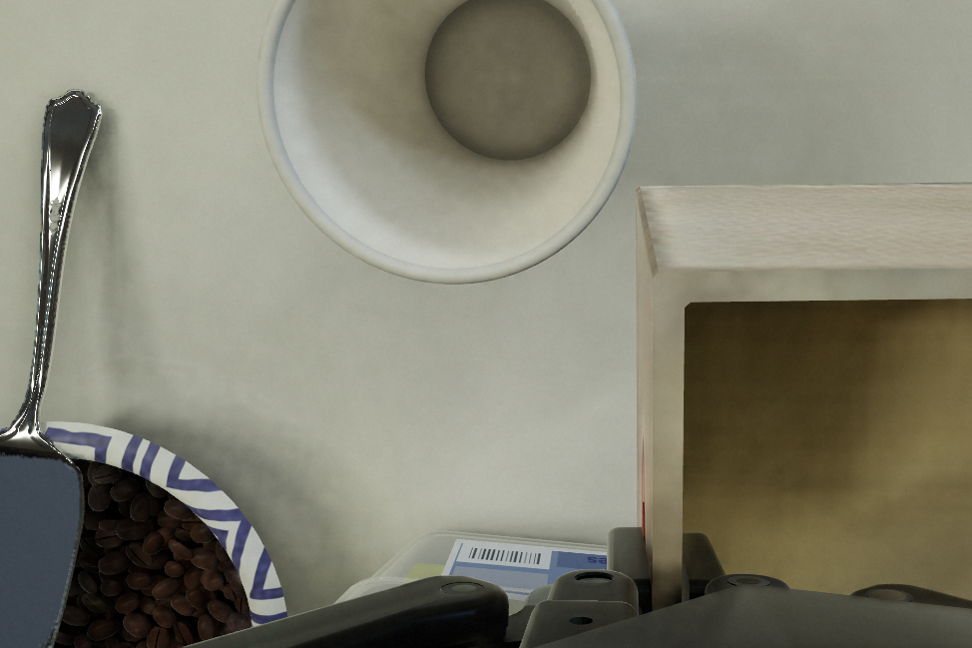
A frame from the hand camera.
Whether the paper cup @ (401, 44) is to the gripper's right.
nope
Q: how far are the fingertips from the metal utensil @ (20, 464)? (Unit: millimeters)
264
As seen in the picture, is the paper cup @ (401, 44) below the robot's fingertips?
nope
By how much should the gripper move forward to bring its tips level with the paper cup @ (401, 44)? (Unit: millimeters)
115
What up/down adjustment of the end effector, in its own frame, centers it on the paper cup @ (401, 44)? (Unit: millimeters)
133 up
